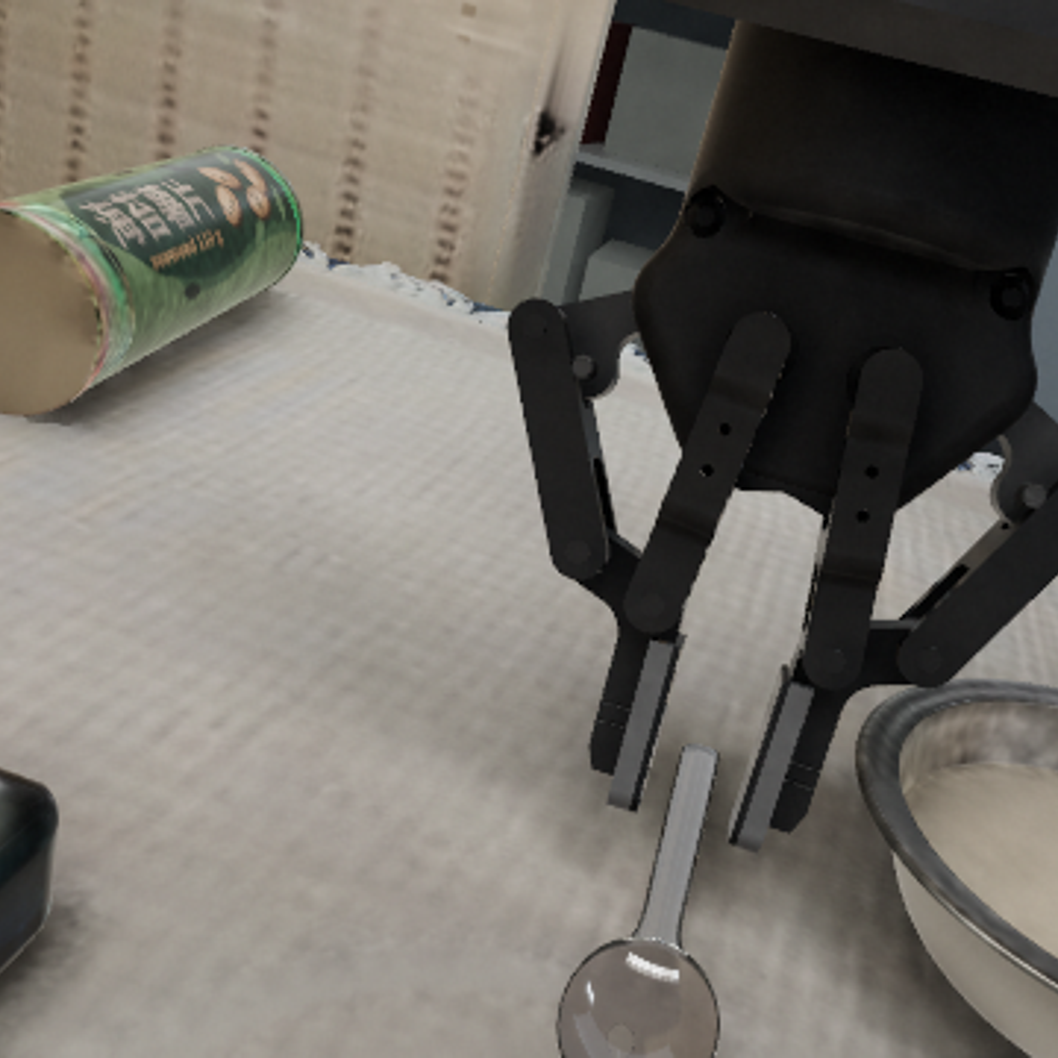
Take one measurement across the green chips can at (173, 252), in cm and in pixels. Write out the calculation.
True size ≈ 6.3 cm
Opposite edges: (131, 168), (207, 319)
Size in pixels = sqrt((207 - 131)^2 + (319 - 168)^2) = 169 px
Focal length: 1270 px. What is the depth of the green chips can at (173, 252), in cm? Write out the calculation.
Depth = focal length * true size / size in pixels = 1270 * 6.3 / 169 = 47.3 cm
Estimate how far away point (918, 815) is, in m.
0.299
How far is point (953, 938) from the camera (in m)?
0.256
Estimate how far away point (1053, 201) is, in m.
0.241
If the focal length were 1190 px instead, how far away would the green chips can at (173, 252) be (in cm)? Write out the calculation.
Depth = focal length * true size / size in pixels = 1190 * 6.3 / 169 = 44.4 cm
